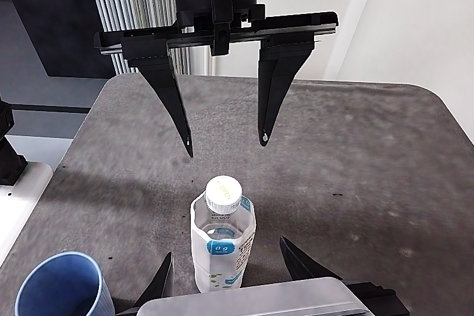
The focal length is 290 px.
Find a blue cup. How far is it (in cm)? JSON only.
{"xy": [74, 299], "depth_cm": 36.3}
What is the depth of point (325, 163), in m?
0.526
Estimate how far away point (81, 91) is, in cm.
197.5
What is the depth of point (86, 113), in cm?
181.4
